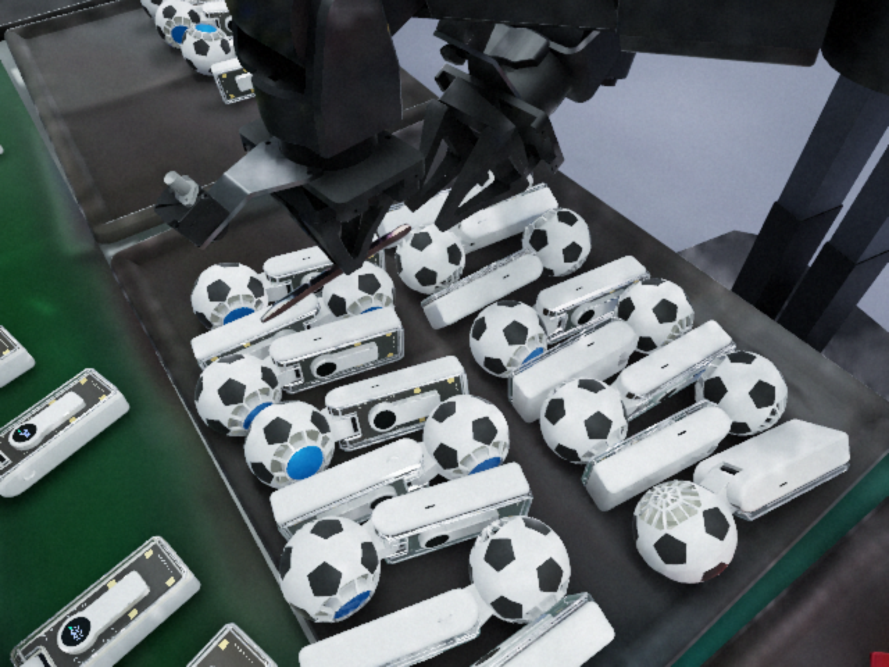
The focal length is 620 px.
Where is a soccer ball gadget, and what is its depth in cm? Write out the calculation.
Position in the image: (732, 378)
Opposite edges: (583, 473), (780, 373)
Apparent size = sqrt((780 - 583)^2 + (473 - 373)^2) = 221 px
Actual size: about 16.4 cm
Depth = focal length * actual size / apparent size = 620 * 16.4 / 221 = 46.0 cm
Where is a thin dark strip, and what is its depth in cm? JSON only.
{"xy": [281, 305], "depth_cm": 41.1}
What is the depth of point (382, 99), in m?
0.329
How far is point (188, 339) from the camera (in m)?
0.564
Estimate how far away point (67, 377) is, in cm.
55.6
